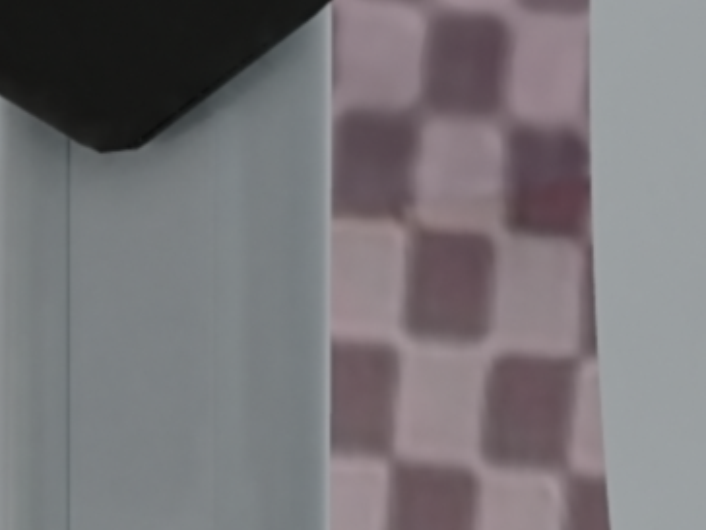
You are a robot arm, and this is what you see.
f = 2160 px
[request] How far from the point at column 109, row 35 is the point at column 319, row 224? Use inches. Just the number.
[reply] 0.6
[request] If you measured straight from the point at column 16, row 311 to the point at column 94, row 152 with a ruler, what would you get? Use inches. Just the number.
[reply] 0.3
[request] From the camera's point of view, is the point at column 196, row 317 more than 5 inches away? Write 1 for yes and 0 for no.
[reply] 0
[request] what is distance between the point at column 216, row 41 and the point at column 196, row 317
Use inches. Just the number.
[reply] 0.5
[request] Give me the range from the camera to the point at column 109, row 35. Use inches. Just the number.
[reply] 3.9
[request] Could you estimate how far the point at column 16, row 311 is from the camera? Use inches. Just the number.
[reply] 4.1
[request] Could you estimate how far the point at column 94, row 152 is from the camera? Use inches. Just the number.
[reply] 4.1
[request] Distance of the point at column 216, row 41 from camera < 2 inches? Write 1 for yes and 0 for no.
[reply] 0
